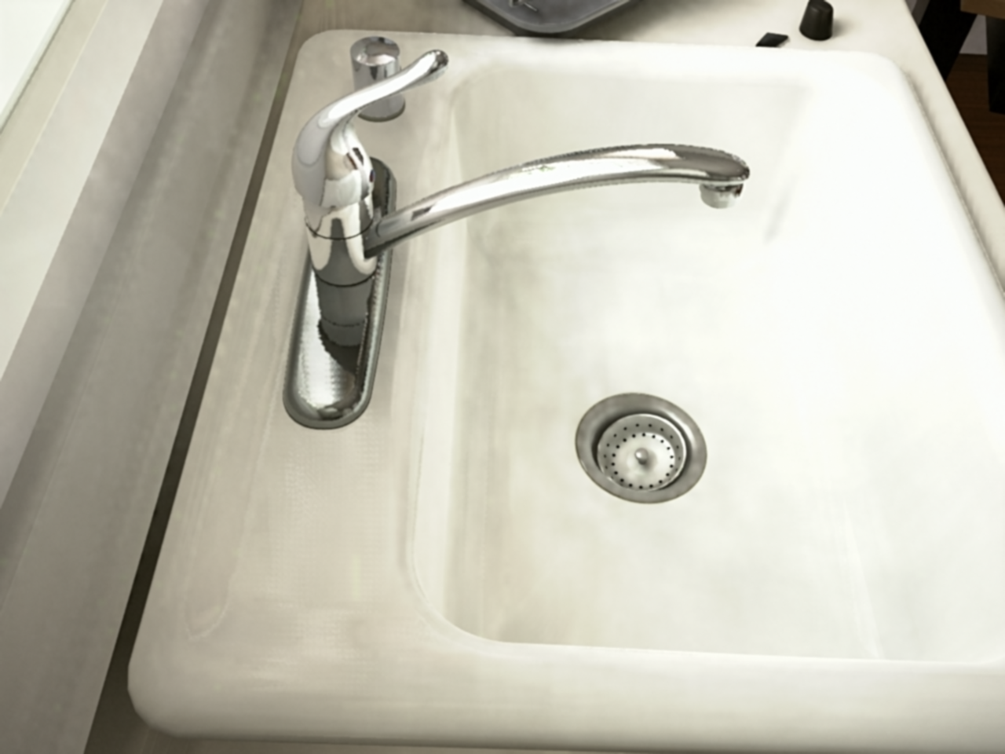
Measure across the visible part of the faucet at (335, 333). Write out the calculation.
Actual size ~ 14.0 cm
Endpoints: (326, 429), (349, 205)
Apparent size = sqrt((349 - 326)**2 + (429 - 205)**2) = 225 px
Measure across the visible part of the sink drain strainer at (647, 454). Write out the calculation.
Actual size ~ 7.8 cm
Endpoints: (600, 438), (683, 466)
Apparent size = sqrt((683 - 600)**2 + (466 - 438)**2) = 88 px
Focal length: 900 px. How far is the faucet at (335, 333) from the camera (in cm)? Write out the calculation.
Depth = focal length * actual size / apparent size = 900 * 14.0 / 225 = 56.0 cm
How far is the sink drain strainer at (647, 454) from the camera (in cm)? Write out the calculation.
Depth = focal length * actual size / apparent size = 900 * 7.8 / 88 = 79.8 cm
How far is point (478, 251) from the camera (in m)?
0.904
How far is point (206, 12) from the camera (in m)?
0.701
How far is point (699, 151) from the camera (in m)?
0.497
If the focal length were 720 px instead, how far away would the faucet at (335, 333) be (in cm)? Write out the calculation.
Depth = focal length * actual size / apparent size = 720 * 14.0 / 225 = 44.8 cm
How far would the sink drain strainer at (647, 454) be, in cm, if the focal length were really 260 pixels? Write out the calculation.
Depth = focal length * actual size / apparent size = 260 * 7.8 / 88 = 23.0 cm
